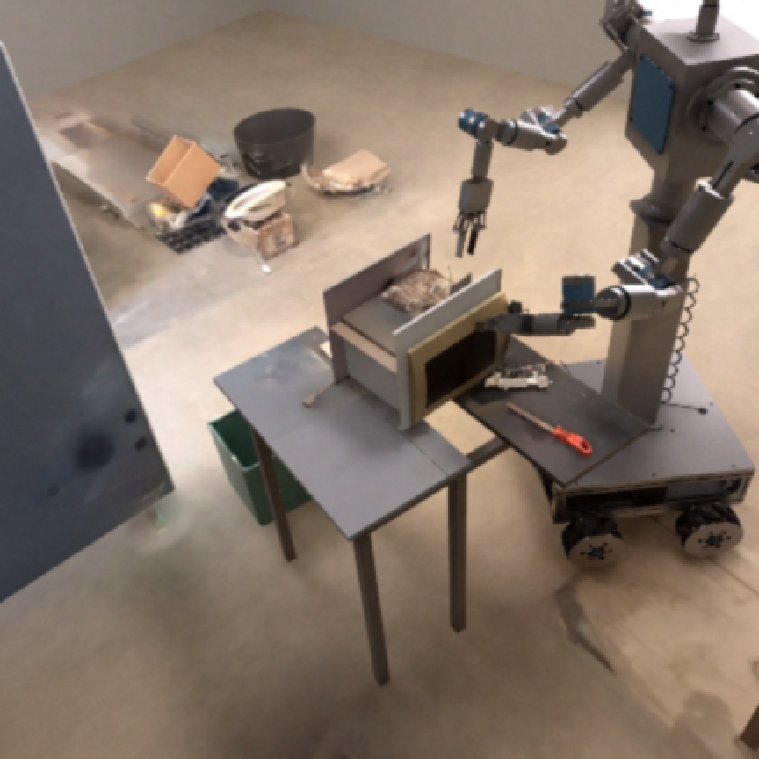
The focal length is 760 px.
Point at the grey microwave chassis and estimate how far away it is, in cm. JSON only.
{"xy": [415, 366], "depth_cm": 175.9}
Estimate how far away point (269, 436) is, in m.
1.98
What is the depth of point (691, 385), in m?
2.52
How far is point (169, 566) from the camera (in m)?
2.68
